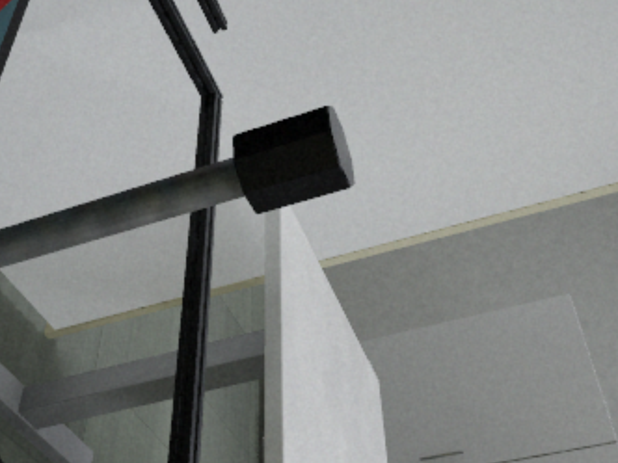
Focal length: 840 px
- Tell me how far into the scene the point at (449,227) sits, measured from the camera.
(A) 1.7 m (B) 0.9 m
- (A)
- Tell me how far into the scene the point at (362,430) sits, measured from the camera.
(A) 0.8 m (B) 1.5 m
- (B)
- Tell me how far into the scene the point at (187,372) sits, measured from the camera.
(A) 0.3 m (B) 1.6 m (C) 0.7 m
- (C)
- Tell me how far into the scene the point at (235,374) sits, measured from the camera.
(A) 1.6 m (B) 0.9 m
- (A)
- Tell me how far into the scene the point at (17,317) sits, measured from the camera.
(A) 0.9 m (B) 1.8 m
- (B)
